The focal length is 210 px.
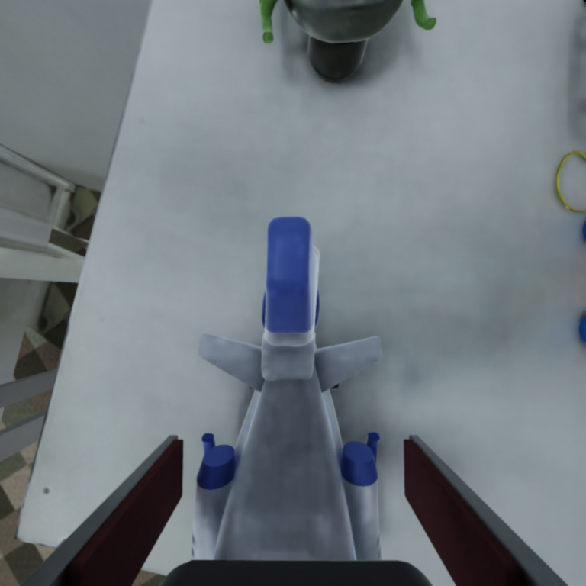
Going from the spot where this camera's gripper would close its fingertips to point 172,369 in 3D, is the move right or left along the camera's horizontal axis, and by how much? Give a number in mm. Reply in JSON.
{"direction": "left", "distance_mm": 81}

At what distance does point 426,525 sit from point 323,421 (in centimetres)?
4.8

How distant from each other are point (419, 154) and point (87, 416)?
288 mm

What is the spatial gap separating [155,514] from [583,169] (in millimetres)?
304

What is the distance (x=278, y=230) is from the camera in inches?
1.25

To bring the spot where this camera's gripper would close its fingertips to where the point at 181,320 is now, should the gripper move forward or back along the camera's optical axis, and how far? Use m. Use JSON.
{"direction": "forward", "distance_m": 0.054}

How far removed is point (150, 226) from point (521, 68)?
284 millimetres

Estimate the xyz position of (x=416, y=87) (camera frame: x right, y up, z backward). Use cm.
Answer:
(8.8, 14.5, -14.6)

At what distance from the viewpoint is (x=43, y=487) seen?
136 millimetres

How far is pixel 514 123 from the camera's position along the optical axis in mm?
145

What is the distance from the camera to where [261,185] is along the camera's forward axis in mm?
143

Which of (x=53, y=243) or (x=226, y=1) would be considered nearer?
(x=226, y=1)

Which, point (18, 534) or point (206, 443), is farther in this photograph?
point (18, 534)

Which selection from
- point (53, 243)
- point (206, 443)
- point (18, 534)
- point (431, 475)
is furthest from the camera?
point (53, 243)

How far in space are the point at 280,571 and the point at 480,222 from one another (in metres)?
0.19

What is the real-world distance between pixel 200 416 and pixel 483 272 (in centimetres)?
21.5

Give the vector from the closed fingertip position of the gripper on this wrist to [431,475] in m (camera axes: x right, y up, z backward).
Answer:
(0.046, 0.011, 0.017)

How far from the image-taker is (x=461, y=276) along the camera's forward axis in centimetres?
14.1

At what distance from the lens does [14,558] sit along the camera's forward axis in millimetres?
956

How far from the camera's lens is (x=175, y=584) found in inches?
0.63

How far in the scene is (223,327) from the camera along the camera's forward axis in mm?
140

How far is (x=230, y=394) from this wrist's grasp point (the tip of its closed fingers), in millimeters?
67

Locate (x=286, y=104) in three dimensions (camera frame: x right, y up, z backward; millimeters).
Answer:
(-5, 132, -145)

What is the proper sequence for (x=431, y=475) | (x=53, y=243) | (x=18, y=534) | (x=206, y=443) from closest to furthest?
1. (x=431, y=475)
2. (x=206, y=443)
3. (x=18, y=534)
4. (x=53, y=243)

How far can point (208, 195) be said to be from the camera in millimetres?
143

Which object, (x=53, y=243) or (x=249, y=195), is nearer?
(x=249, y=195)

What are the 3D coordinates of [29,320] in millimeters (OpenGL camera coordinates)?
(-1273, -131, -996)
